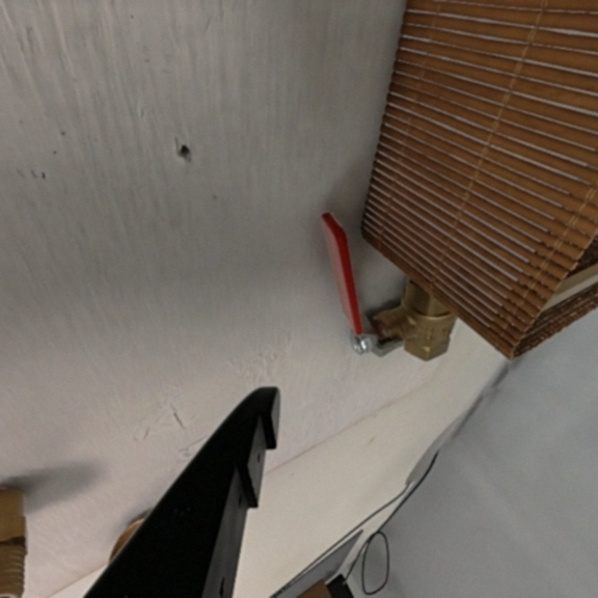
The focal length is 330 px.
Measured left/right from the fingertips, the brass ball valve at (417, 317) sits 3.6 centimeters right.
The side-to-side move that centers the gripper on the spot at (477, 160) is 3.1 centimeters right.
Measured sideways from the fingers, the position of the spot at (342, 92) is 0.2 centimeters left.
